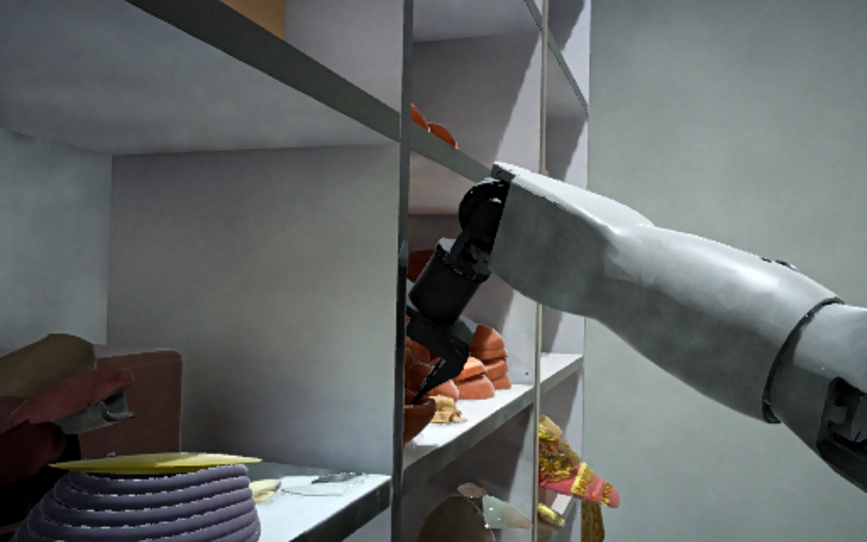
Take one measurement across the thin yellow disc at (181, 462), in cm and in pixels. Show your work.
Physical size ~ 12.4 cm
Endpoints: (59, 467), (258, 459)
Size in pixels = sqrt((258 - 59)**2 + (467 - 459)**2) = 199 px
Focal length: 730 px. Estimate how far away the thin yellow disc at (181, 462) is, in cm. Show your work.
Distance = focal length * physical size / size in pixels = 730 * 12.4 / 199 = 45.5 cm
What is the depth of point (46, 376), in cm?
48.8
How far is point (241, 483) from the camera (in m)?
0.477
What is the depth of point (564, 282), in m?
0.587
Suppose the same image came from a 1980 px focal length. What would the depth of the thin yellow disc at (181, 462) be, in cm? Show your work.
Distance = focal length * physical size / size in pixels = 1980 * 12.4 / 199 = 123.4 cm
